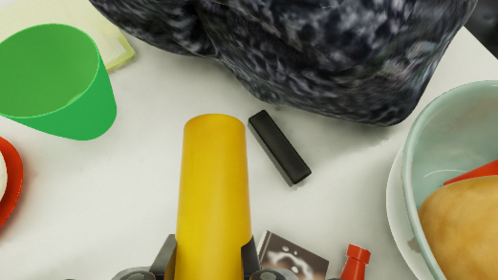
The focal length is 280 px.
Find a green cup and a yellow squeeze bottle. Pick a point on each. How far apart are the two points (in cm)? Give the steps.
Green cup: pixel (55, 91), depth ≈ 24.6 cm
Yellow squeeze bottle: pixel (202, 264), depth ≈ 10.7 cm
Gap across the image ≈ 16.1 cm
Depth gap = 24.6 - 10.7 = 13.9 cm
Straight-line distance = sqrt(gap across the image^2 + depth gap^2) = sqrt(16.1^2 + 13.9^2) = 21.3 cm
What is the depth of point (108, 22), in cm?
29.8
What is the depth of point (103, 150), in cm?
24.5
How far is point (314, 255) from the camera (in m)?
0.197
